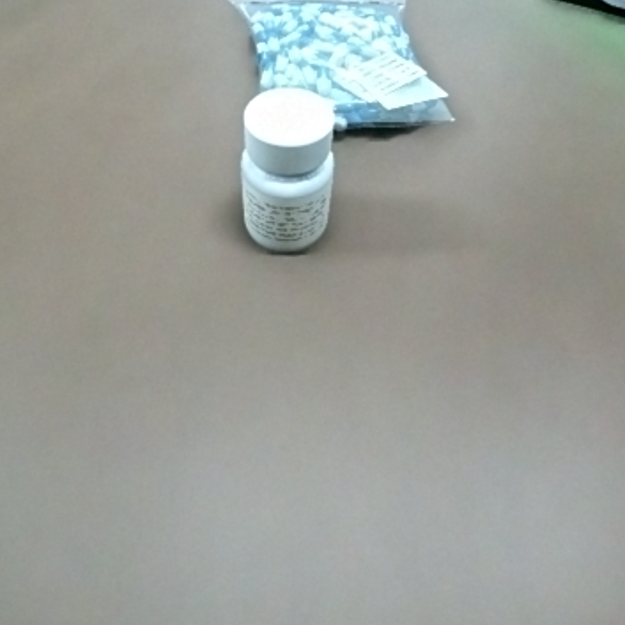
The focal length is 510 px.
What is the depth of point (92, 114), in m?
0.234
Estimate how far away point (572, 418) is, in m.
0.170
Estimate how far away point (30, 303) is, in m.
0.169
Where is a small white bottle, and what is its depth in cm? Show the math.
Pixel: (278, 216)
Endpoints: (242, 199), (329, 202)
Size in pixels = √((329 - 242)² + (202 - 199)²) = 87 px
Real size ≈ 3.1 cm
Distance from the camera = focal length · real size / size in pixels = 510 · 3.1 / 87 = 18.2 cm
